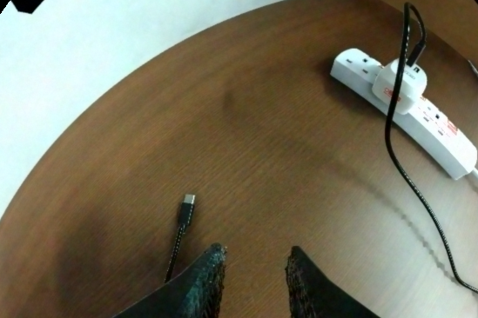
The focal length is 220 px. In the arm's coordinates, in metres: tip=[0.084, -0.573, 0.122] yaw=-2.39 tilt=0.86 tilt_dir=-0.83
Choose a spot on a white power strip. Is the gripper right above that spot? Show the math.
White power strip: at (431, 134)
Going straight down, the gripper lands at: (258, 262)
Gap right in the image: about 0.177 m
Gap up in the image: about 0.116 m
Image right, in the arm's axes = (cos(yaw), sin(yaw)) = (cos(-2.39), sin(-2.39)) = (-0.731, -0.683)
Image up, in the arm's axes = (-sin(yaw), cos(yaw)) = (0.683, -0.731)
Move = gap right * image right + gap up * image up = 0.177 * (-0.731, -0.683) + 0.116 * (0.683, -0.731) = (-0.050, -0.206) m
Goal = tip + move = (0.084, -0.573) + (-0.050, -0.206) = (0.034, -0.779) m
Distance to move = sqrt((-0.050)^2 + (-0.206)^2) = 0.212 m
Lined up (within 0.02 m)? 0.212 >= 0.02, so no
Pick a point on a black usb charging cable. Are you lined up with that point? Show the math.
Black usb charging cable: at (403, 55)
Going straight down, the gripper lands at: (258, 262)
Gap right in the image: about 0.079 m
Gap up in the image: about 0.099 m
Image right, in the arm's axes = (cos(yaw), sin(yaw)) = (cos(-2.39), sin(-2.39)) = (-0.731, -0.683)
Image up, in the arm's axes = (-sin(yaw), cos(yaw)) = (0.683, -0.731)
Move = gap right * image right + gap up * image up = 0.079 * (-0.731, -0.683) + 0.099 * (0.683, -0.731) = (0.010, -0.126) m
Goal = tip + move = (0.084, -0.573) + (0.010, -0.126) = (0.094, -0.699) m
Distance to move = sqrt(0.010^2 + (-0.126)^2) = 0.126 m
Lined up (within 0.02 m)? 0.126 >= 0.02, so no
